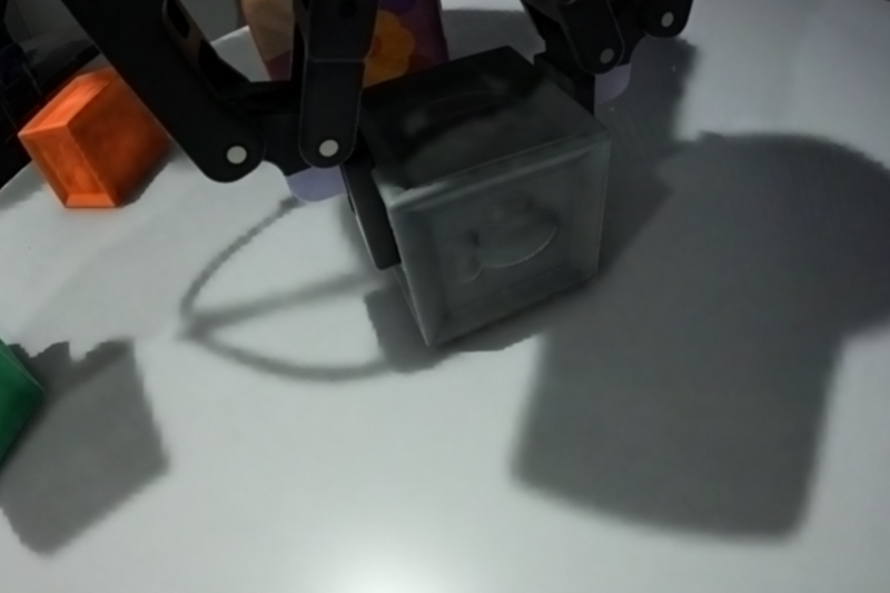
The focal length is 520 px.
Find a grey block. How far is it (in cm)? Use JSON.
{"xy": [495, 159], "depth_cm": 11.5}
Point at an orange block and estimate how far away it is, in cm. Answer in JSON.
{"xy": [97, 140], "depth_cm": 19.8}
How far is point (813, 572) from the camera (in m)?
0.091
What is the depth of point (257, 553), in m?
0.109
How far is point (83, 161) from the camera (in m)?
0.197
